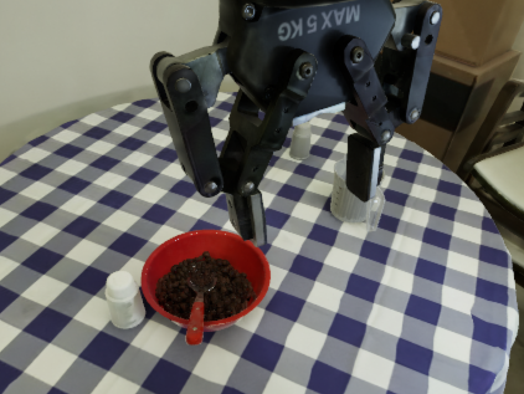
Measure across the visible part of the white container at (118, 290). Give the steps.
Physical span: about 3.9 cm
Opposite edges: (108, 303), (141, 295)
Span in the image = sqrt((141 - 108)^2 + (303 - 295)^2) = 34 px
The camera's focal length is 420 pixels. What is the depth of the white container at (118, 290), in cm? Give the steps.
Distance from the camera = focal length * physical span / span in the image = 420 * 3.9 / 34 = 48.2 cm
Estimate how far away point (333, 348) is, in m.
0.532
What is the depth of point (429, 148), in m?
1.413
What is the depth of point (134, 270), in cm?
60.7
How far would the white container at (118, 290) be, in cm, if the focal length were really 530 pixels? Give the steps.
Distance from the camera = focal length * physical span / span in the image = 530 * 3.9 / 34 = 60.8 cm
